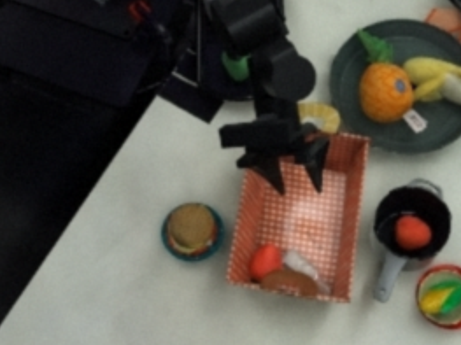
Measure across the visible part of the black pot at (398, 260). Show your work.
Actual size ≈ 11.6 cm
Opposite edges: (377, 206), (427, 266)
Size in pixels = √((427 - 377)² + (266 - 206)²) = 78 px
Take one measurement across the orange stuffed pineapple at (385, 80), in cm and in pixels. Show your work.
Actual size ≈ 7.8 cm
Opposite edges: (359, 92), (404, 73)
Size in pixels = √((404 - 359)² + (92 - 73)²) = 49 px
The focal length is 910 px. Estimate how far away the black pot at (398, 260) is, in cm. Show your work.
Depth = focal length · actual size / size in pixels = 910 · 11.6 / 78 = 135.3 cm
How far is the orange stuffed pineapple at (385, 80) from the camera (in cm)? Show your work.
Depth = focal length · actual size / size in pixels = 910 · 7.8 / 49 = 144.9 cm
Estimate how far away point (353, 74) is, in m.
1.551
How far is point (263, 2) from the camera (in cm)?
115.3
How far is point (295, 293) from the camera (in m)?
1.309
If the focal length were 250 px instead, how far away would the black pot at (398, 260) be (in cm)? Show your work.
Depth = focal length · actual size / size in pixels = 250 · 11.6 / 78 = 37.2 cm
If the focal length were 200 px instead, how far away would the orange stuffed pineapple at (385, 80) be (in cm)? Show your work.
Depth = focal length · actual size / size in pixels = 200 · 7.8 / 49 = 31.8 cm
